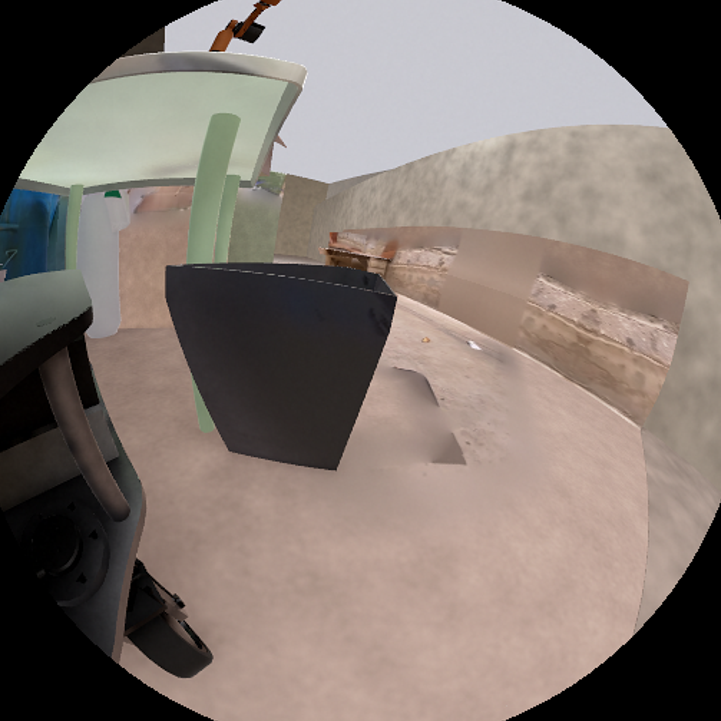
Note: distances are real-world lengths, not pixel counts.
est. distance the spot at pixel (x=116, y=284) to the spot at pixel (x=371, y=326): 125.5 centimeters
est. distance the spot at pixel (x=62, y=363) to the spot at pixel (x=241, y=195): 135.6 centimeters
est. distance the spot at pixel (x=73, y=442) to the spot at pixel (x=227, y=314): 29.7 centimeters
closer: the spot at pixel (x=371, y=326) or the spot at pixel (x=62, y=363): the spot at pixel (x=62, y=363)
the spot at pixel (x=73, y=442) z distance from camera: 7.8 centimeters
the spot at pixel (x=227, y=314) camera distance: 35.2 centimeters
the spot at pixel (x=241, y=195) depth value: 105.7 centimeters
